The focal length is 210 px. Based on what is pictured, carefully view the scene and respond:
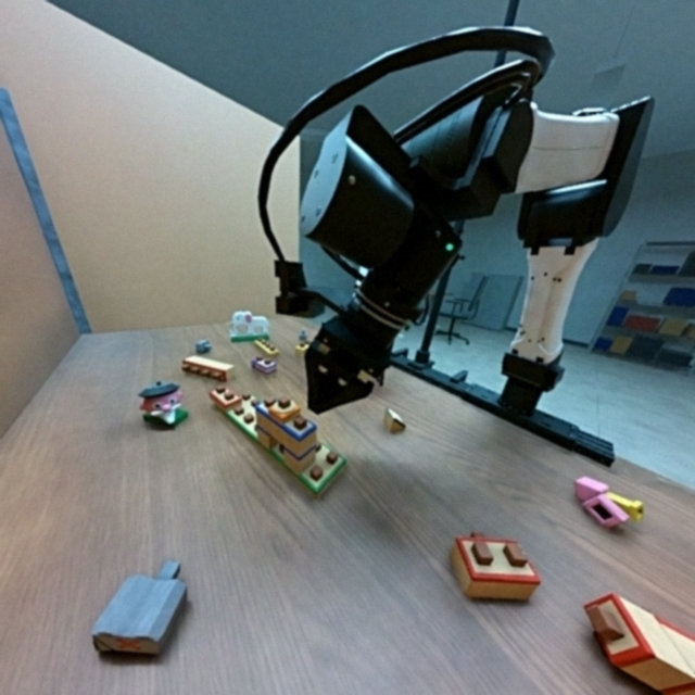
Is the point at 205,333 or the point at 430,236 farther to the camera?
the point at 205,333

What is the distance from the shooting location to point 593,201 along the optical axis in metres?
0.248

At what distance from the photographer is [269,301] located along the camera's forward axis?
3.491 ft

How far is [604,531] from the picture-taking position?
26.4cm

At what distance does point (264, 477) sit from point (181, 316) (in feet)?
2.758

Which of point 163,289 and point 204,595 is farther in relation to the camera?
point 163,289

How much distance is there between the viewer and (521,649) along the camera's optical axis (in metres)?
0.172

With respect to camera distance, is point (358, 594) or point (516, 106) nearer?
point (516, 106)

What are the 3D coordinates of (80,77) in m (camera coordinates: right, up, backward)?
(-0.696, 0.704, -0.550)

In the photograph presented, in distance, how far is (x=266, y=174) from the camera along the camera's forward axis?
0.121 m

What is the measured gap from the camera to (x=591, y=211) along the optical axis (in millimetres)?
251

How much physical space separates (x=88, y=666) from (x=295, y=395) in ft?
1.161

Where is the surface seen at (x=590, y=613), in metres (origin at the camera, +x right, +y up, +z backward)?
(0.199, -0.218, -0.173)

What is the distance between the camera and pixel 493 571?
0.630 feet

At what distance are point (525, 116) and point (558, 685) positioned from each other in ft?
1.305

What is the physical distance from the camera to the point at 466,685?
0.155 meters

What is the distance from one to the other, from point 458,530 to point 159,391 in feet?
1.532
